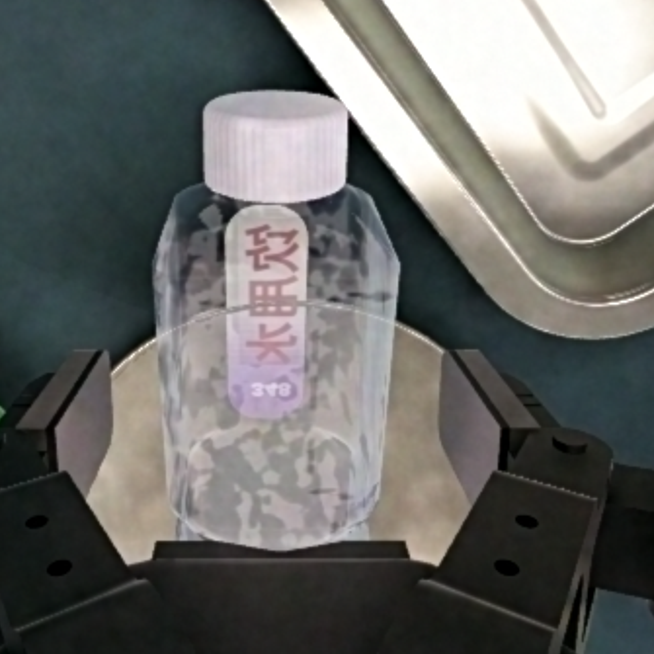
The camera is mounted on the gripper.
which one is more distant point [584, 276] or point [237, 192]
point [584, 276]
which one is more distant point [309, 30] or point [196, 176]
point [196, 176]
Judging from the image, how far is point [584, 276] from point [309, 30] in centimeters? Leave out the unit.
9.7
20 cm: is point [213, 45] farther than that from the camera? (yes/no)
No.
